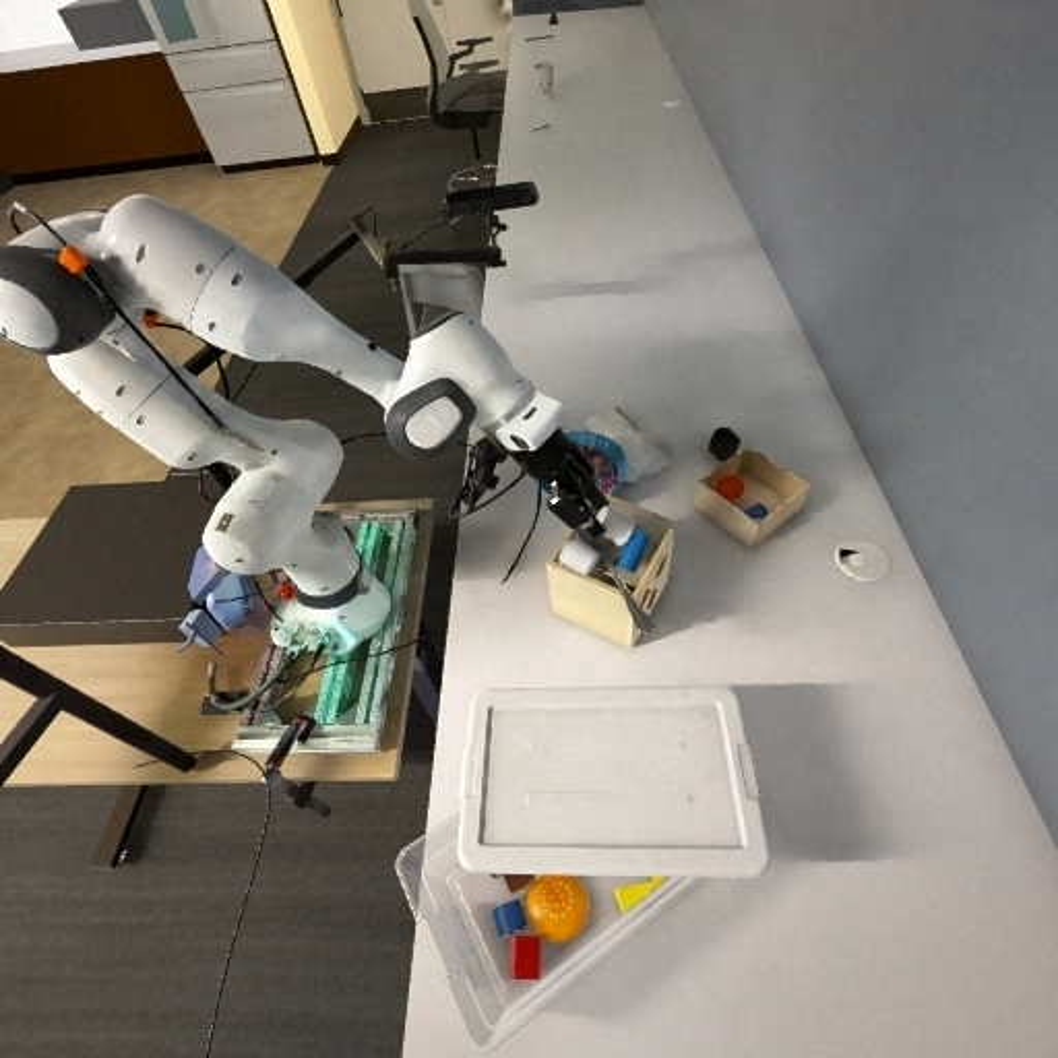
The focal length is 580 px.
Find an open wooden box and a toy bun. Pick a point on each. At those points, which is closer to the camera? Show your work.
Open wooden box: at (763, 478), depth ≈ 105.3 cm
Toy bun: at (561, 918), depth ≈ 67.0 cm
Comparison: 67.0 < 105.3
Answer: toy bun
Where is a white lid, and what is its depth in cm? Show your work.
Location: (672, 759)
Edges: (461, 782), (759, 782)
Span in pixels = 759 - 461 = 298 px
Real span ≈ 34.0 cm
Depth = focal length * real span / span in pixels = 580 * 34.0 / 298 = 66.2 cm
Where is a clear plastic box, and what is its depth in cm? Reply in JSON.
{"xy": [476, 949], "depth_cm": 67.8}
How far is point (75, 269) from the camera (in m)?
0.551
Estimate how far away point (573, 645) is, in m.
0.906
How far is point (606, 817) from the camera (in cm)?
64.2
